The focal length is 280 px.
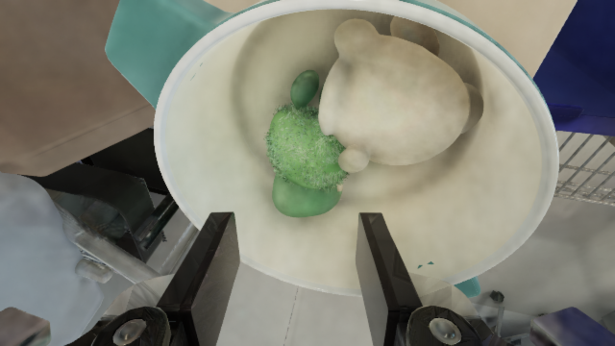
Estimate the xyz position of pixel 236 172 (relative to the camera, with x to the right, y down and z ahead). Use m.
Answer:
(-0.037, 0.000, 0.147)

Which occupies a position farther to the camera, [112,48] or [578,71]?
[578,71]

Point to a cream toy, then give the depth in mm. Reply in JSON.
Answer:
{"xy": [374, 90], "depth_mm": 98}

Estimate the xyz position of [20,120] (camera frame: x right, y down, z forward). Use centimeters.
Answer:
(-27.4, -5.0, 26.4)

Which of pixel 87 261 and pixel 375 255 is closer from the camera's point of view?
pixel 375 255

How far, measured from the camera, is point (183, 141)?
105 millimetres

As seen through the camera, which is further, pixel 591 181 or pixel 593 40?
pixel 591 181

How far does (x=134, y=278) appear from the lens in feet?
2.163

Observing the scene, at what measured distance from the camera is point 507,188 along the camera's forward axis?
0.311ft

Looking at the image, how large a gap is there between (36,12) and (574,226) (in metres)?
1.909

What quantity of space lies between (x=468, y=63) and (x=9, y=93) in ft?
1.196

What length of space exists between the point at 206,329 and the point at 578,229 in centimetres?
185.3

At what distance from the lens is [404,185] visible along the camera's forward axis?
0.516 feet

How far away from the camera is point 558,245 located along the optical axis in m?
1.427

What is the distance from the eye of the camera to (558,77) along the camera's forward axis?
23.8 centimetres

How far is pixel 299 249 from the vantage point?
0.486ft

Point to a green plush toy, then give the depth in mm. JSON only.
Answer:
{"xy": [292, 154], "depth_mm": 123}

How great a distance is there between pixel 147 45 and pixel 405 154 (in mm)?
92

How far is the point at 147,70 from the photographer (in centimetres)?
7.8
